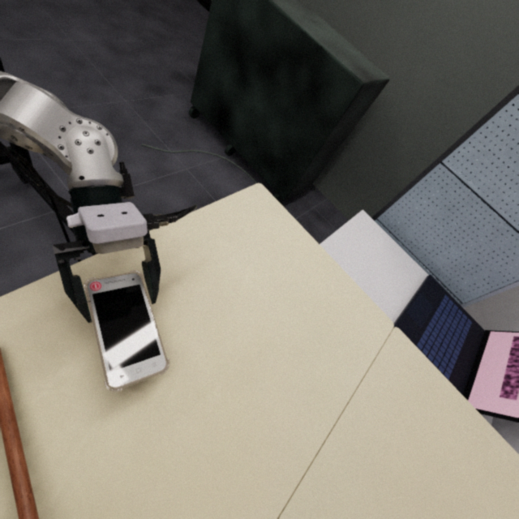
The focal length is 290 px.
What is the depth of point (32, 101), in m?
0.261
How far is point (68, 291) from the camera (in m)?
0.297
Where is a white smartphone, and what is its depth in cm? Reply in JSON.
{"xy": [123, 365], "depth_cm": 30.2}
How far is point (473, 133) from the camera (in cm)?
74.3
